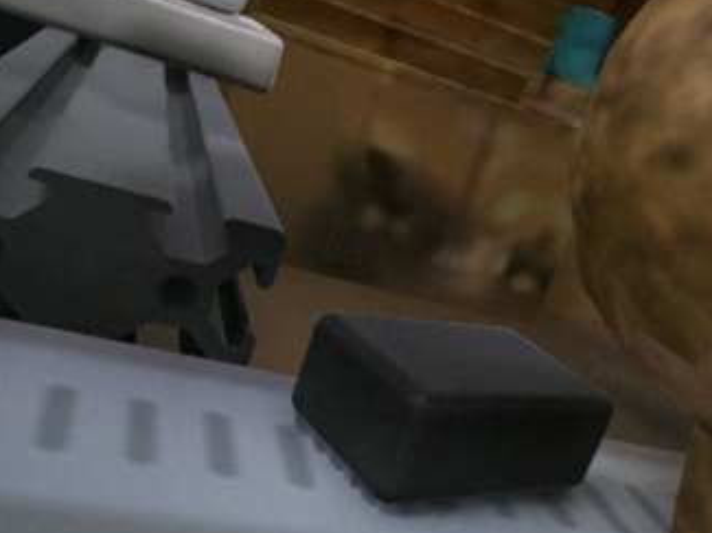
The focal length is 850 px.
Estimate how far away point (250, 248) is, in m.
0.14
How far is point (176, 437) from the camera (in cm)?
11.9
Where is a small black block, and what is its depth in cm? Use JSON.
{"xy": [463, 409], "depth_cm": 11.8}
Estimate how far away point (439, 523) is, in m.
0.12
